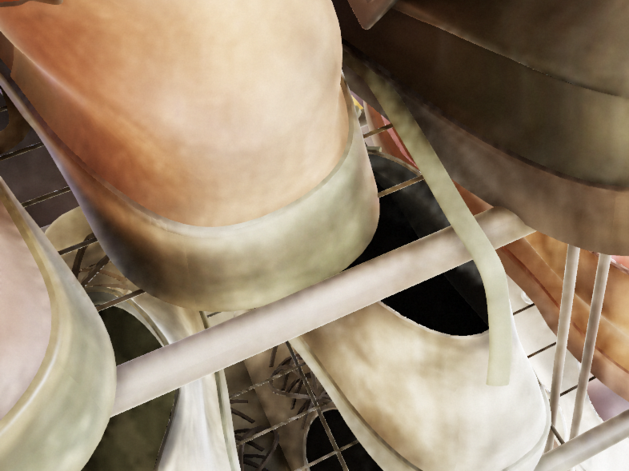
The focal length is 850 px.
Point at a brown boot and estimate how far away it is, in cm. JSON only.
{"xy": [187, 142], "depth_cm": 19.9}
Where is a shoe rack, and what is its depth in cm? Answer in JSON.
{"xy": [336, 304], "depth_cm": 24.6}
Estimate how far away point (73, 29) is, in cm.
19.0
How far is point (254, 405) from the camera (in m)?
0.630
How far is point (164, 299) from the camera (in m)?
0.242
